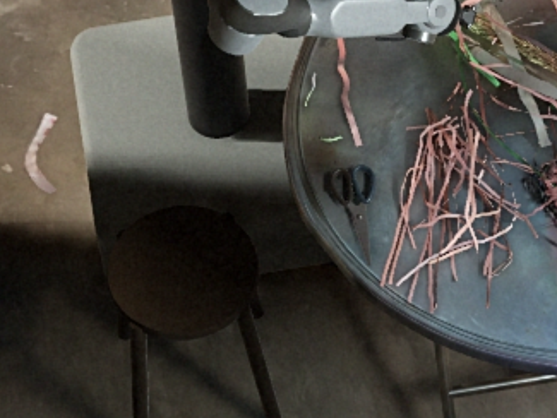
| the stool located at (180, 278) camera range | 486 centimeters |
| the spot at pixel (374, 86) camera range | 464 centimeters |
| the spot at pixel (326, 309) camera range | 532 centimeters |
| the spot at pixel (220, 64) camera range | 503 centimeters |
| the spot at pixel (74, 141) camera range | 559 centimeters |
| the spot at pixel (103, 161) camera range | 523 centimeters |
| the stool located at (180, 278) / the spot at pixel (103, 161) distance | 47 centimeters |
